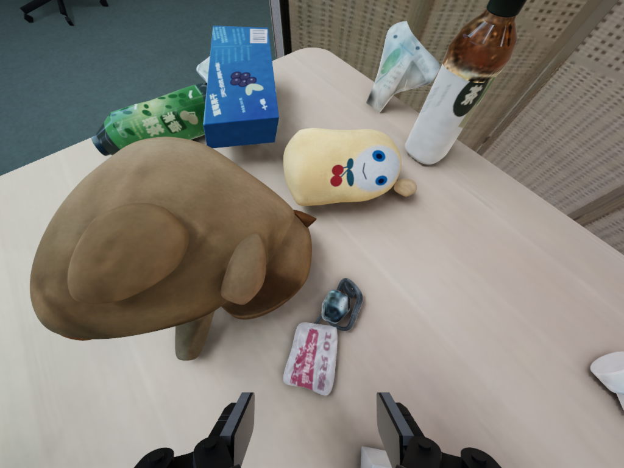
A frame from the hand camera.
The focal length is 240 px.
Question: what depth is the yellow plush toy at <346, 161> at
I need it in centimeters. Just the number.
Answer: 30.2

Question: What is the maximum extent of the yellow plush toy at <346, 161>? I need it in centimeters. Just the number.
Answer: 15.4

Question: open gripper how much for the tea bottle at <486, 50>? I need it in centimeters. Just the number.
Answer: 6.3

